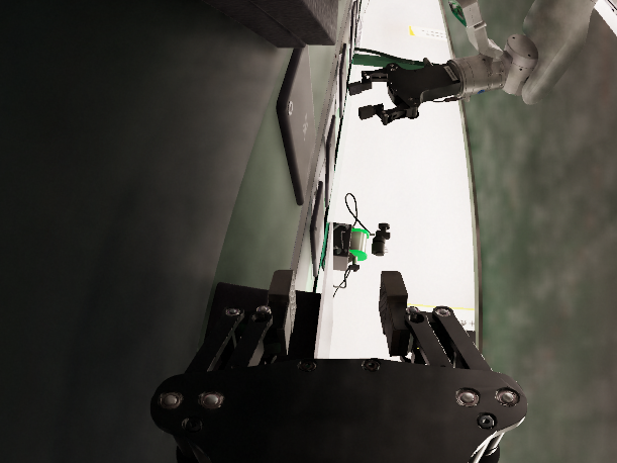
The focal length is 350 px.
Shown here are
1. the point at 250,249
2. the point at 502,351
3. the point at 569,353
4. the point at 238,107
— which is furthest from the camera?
the point at 502,351

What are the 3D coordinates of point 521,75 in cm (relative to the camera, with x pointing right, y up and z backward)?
(31.0, 22.6, -41.1)

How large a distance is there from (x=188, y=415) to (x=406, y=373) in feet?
0.174

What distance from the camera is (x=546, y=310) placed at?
48.3 centimetres

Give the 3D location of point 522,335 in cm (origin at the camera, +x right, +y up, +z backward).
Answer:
(39.6, -20.0, -55.4)

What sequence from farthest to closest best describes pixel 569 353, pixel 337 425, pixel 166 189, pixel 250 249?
pixel 569 353 → pixel 250 249 → pixel 166 189 → pixel 337 425

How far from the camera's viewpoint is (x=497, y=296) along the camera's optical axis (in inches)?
27.62

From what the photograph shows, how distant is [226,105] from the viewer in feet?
0.581

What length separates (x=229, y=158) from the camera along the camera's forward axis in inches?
7.57

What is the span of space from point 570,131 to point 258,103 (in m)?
0.514

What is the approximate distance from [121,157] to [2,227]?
0.050m

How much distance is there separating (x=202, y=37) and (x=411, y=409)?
16.1 cm

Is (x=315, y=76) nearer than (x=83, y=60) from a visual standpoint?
No

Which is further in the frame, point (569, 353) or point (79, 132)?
point (569, 353)

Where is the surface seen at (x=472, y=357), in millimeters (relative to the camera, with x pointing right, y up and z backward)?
(45, -36, -87)

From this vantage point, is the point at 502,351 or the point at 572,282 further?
the point at 502,351

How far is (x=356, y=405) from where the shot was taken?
72 mm

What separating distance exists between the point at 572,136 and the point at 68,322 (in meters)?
0.632

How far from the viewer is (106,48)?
0.083 meters

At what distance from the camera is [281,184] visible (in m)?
0.375

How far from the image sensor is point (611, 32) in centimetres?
30.1

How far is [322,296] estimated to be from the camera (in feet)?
0.522

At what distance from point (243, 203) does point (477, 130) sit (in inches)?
36.33
